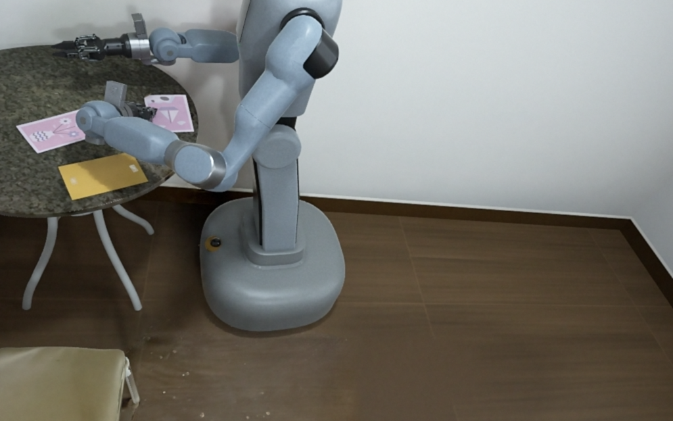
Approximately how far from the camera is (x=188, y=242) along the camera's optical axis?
210.5cm

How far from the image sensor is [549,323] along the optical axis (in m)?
2.272

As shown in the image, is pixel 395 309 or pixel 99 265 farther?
pixel 395 309

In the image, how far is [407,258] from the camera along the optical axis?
92.25 inches

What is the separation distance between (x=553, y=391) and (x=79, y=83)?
2.146m

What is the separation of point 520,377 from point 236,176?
1.581m

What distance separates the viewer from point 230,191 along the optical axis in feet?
7.340

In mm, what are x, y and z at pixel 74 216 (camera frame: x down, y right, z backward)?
(27, -1129, -2058)

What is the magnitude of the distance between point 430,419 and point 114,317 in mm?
1255

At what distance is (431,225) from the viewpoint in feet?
8.339

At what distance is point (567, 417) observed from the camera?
195.4 cm

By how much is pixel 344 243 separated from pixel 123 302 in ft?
3.266

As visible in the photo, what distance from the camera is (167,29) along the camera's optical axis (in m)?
1.418

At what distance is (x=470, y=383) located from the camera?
195.5 cm

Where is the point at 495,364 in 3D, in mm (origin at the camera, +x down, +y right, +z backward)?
(658, 684, -2047)

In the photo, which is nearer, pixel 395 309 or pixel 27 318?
pixel 27 318

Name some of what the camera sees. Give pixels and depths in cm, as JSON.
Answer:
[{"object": "yellow rectangular sheet", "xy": [105, 170], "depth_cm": 128.2}, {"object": "pink flower card", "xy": [40, 129], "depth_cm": 132.5}]

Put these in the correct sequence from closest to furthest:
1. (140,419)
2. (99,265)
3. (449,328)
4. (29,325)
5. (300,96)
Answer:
(300,96) → (140,419) → (29,325) → (99,265) → (449,328)
